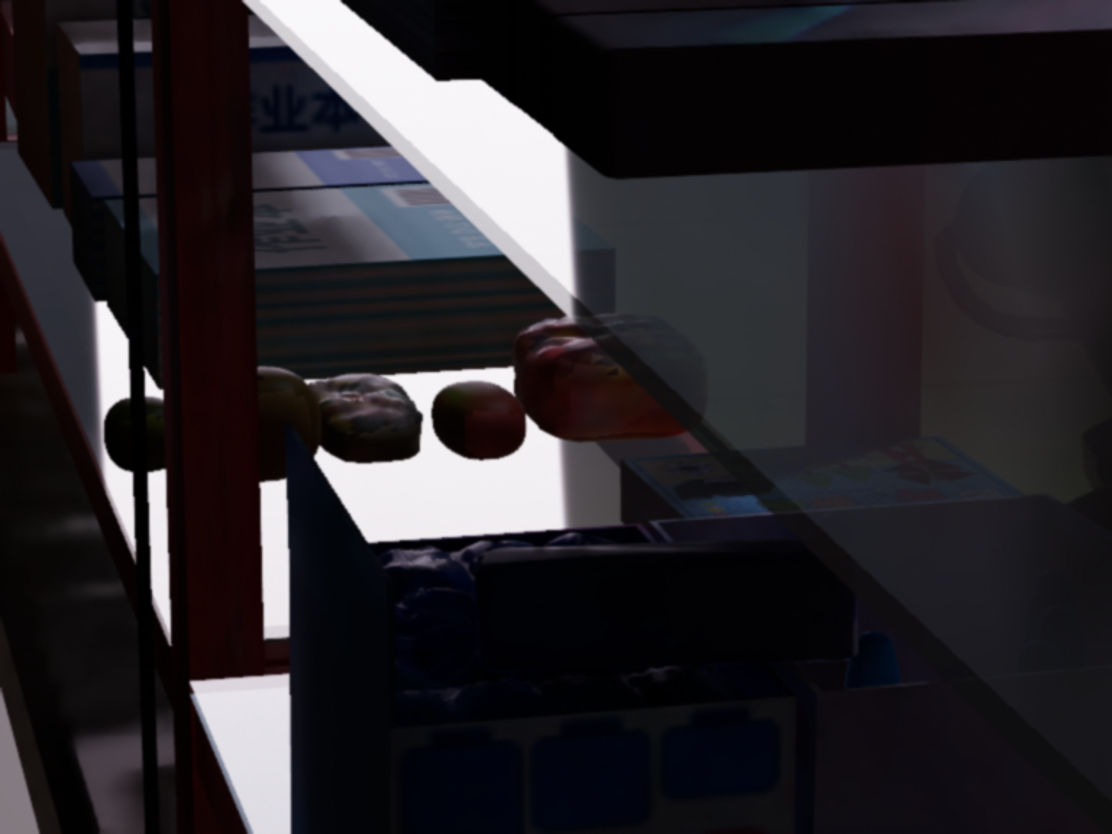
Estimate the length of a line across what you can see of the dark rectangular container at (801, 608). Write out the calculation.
Real span ≈ 10.3 cm
Edge pixels: (476, 610), (855, 598)
Span in the image = √((855 - 476)² + (610 - 598)²) = 379 px
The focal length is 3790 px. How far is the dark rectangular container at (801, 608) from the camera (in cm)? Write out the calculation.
Distance = focal length · real span / span in the image = 3790 · 10.3 / 379 = 103.0 cm
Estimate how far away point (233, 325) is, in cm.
144.2
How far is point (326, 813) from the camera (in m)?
1.094
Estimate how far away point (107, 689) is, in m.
1.977
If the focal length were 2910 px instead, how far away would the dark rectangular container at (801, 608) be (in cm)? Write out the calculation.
Distance = focal length · real span / span in the image = 2910 · 10.3 / 379 = 79.1 cm
